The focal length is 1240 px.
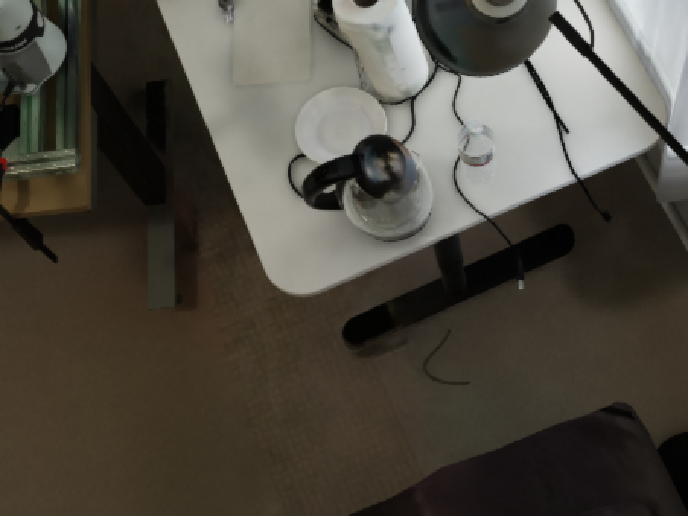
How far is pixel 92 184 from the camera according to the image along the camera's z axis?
97.58 inches

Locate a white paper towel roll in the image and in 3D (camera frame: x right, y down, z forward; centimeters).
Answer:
(390, 35), at (8.0, -37.9, 210.5)

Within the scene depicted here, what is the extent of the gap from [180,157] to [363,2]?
117.7 centimetres

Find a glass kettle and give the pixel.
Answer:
(401,184)

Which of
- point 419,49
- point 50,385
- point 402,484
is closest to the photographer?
point 419,49

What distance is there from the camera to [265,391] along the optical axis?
294.5cm

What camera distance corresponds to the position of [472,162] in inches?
83.80

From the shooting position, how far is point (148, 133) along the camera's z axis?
3.120m

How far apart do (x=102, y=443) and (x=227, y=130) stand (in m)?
0.985

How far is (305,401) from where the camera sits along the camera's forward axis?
292.2 cm

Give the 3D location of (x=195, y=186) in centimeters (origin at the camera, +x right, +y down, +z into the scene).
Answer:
(-37.9, -18.3, 315.8)

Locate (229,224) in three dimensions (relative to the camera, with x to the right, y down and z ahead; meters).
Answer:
(-0.289, -0.084, 3.108)

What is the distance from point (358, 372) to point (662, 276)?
749mm

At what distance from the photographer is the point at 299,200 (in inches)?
89.80

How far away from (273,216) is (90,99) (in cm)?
48.0

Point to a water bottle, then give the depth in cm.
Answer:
[475,166], 214.5 cm

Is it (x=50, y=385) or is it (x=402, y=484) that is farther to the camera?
(x=50, y=385)

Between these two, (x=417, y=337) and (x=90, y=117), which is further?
(x=417, y=337)

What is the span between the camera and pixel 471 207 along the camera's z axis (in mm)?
2224

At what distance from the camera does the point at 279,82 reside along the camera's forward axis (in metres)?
2.371
